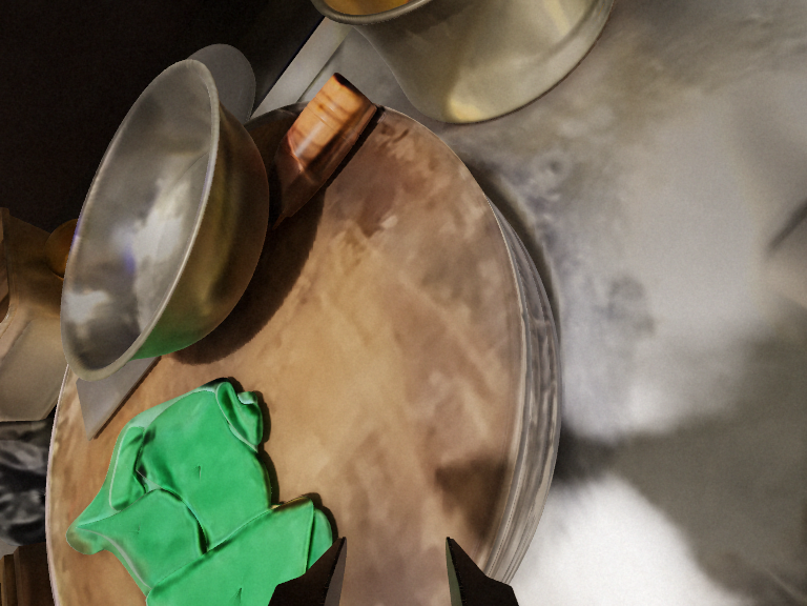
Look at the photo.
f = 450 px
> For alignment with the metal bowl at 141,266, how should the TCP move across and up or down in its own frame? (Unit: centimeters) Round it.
20 cm to the left and 10 cm up.
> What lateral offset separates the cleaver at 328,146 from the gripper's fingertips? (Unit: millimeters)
45 mm to the left.
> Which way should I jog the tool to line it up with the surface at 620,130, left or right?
Right.
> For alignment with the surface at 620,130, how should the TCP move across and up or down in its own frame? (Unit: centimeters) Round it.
15 cm to the right and 19 cm up.
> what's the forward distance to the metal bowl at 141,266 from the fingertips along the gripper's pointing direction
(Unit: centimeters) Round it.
Approximately 21 cm.
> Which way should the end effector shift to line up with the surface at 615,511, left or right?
Right.
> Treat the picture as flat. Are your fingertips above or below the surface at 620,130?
Below.
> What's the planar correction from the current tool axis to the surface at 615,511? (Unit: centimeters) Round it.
12 cm to the right and 4 cm down.
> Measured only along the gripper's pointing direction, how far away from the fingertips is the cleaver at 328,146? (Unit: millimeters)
Approximately 142 mm.
